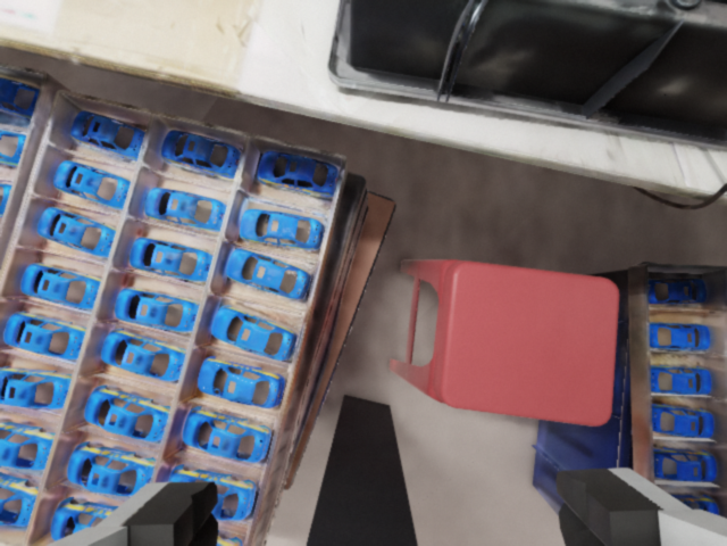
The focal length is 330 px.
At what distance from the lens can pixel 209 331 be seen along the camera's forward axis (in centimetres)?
50.2

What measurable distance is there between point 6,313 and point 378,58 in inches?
25.15

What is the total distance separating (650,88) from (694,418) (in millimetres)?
665

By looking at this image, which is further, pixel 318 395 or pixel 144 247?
pixel 318 395

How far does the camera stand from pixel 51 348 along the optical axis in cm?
51.3

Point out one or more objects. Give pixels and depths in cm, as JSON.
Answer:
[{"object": "red stool", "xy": [566, 364], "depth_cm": 53.8}]

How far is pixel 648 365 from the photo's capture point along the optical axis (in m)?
0.61

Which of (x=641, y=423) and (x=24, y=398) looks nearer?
(x=24, y=398)

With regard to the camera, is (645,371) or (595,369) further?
(645,371)

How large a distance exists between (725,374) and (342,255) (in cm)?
74.7

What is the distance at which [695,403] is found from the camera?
645 mm

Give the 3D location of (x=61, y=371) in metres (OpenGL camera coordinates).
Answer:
(-0.465, -0.152, -0.510)

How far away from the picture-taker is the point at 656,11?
201 millimetres

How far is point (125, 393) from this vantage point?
502 millimetres

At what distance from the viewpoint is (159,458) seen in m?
0.46

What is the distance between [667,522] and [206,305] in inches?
19.91

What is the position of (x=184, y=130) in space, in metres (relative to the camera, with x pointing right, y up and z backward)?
(-0.282, 0.225, -0.522)

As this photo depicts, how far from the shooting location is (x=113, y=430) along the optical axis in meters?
0.46
